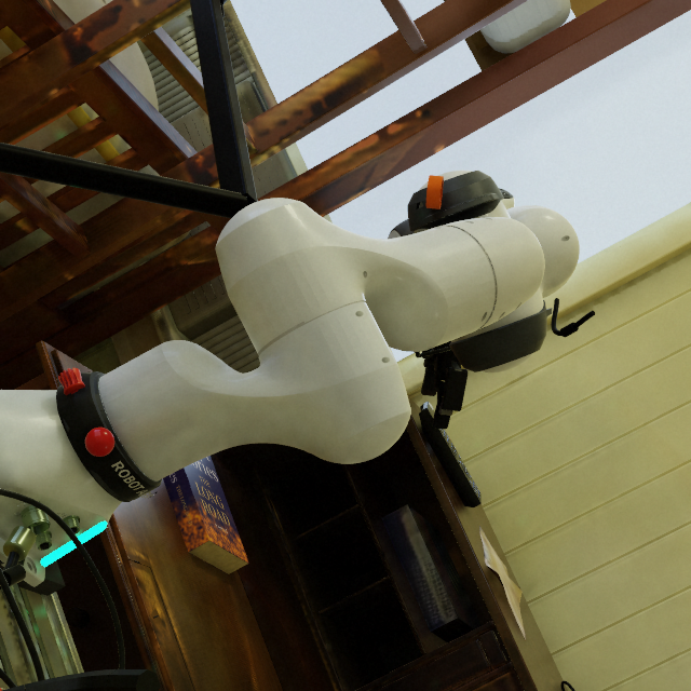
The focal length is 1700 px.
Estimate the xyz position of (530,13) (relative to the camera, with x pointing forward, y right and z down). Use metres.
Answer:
(2.674, 0.292, -0.524)

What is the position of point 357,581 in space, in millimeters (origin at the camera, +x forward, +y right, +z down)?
(2613, 19, 364)

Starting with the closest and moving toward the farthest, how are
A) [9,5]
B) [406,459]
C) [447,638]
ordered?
[9,5] → [447,638] → [406,459]

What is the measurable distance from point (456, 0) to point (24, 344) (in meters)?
0.93

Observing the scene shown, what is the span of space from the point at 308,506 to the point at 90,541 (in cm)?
45.6

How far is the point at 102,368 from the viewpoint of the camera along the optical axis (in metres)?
2.98

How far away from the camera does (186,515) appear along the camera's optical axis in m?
2.03

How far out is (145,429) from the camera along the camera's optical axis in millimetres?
1513

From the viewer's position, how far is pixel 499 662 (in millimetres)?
2238

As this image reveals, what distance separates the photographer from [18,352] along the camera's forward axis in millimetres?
2866

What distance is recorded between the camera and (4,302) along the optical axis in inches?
99.71

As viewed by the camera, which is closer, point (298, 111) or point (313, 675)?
point (313, 675)

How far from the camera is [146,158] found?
2.55m

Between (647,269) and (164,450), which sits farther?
(647,269)

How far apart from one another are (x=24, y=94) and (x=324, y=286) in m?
0.84

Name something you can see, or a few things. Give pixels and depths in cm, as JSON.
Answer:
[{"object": "dark blue book", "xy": [209, 513], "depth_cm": 206.0}, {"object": "long grey box", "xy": [420, 542], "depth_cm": 242.0}, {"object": "black remote control", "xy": [461, 486], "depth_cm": 241.2}, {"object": "crumpled beige paper", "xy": [497, 570], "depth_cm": 237.1}]

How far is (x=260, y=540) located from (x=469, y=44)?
0.97 m

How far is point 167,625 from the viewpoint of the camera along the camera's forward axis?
184.0 cm
